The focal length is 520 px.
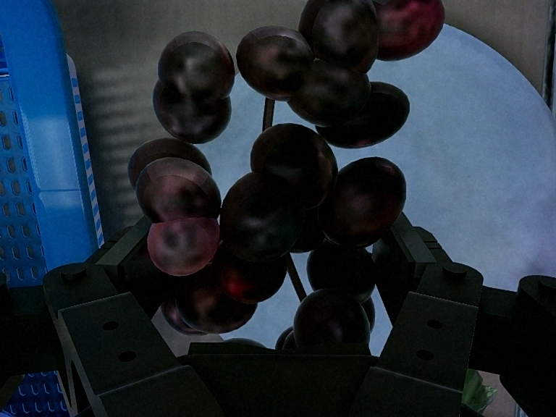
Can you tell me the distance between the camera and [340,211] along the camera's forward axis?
0.410ft

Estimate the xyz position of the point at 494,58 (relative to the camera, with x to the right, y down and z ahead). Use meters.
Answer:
(0.102, -0.071, 0.243)

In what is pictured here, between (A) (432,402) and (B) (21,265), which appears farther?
(B) (21,265)

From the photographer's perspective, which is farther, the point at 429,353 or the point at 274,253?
the point at 274,253

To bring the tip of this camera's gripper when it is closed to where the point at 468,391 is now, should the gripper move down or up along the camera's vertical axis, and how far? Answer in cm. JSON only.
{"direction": "down", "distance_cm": 5.0}

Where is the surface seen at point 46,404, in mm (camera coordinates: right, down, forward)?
(-138, 117, 310)

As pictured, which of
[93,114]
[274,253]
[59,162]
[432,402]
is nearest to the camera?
[432,402]

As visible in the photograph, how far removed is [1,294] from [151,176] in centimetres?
3.9

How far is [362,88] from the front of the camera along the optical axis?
0.418 ft

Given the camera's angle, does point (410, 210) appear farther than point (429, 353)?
Yes

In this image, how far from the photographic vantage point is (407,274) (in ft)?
0.393

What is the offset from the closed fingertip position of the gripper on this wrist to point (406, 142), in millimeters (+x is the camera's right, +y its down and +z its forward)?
(68, -44, 114)

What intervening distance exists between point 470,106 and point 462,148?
0.022 metres

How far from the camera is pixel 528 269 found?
27.8 centimetres

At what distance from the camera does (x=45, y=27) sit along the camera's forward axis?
0.515 ft

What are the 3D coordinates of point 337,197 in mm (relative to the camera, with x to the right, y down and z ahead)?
(14, -3, 126)

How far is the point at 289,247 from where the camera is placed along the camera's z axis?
12.4 centimetres

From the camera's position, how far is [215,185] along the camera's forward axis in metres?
0.126

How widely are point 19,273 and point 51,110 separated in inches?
6.38

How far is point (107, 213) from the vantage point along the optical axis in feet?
0.922

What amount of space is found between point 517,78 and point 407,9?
0.149 metres

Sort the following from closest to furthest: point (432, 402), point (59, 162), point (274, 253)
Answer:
point (432, 402) < point (274, 253) < point (59, 162)

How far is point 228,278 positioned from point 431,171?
0.177 meters

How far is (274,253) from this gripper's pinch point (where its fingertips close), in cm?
3.3

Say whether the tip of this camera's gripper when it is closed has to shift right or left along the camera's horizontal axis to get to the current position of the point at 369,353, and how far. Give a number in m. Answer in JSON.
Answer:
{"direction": "right", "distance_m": 0.017}

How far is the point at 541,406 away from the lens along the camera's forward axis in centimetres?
10.2
